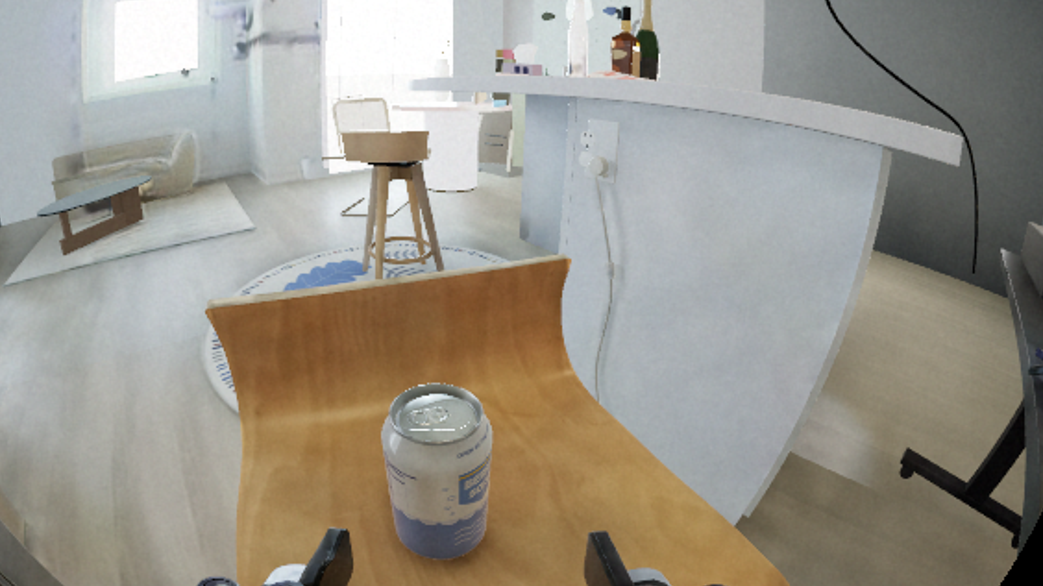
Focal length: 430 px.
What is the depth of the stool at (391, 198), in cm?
181.0
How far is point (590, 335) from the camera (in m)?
0.876
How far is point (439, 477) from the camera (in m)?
0.208
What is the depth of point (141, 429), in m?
0.934
